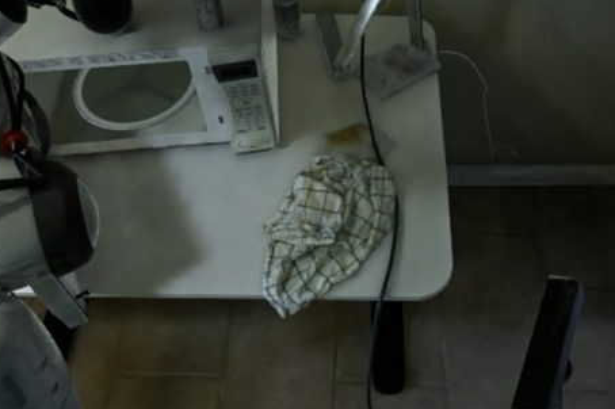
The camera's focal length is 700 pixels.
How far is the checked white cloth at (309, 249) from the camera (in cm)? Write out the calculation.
Actual span: about 35.4 cm
Opposite edges: (271, 304), (371, 164)
Span in pixels = sqrt((371 - 271)^2 + (304 - 164)^2) = 172 px
Distance from the camera = focal length * actual span / span in pixels = 700 * 35.4 / 172 = 144.1 cm
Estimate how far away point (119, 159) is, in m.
1.531
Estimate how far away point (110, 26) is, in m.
1.294
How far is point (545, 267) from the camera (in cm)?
215.2
